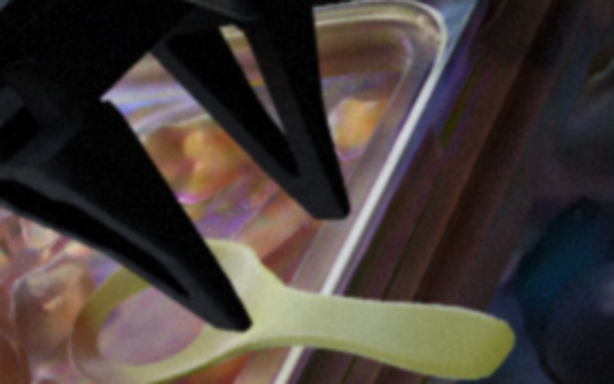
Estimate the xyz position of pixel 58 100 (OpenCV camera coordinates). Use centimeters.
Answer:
(-5.1, -1.9, 31.4)

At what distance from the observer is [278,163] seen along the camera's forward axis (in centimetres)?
38.5

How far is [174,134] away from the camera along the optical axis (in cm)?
54.1

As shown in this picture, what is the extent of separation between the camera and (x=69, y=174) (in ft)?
1.027

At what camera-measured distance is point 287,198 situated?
0.500 meters

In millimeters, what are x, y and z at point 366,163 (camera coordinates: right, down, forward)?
(18, -9, 476)

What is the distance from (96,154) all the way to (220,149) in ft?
0.718

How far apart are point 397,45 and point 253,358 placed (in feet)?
0.499

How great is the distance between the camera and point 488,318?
0.355m

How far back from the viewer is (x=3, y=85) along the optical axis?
1.165 feet

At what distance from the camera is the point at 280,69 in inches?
13.89

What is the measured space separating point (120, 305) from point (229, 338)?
7.0cm

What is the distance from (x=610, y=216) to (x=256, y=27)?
0.905m

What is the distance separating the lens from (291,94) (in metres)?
0.357
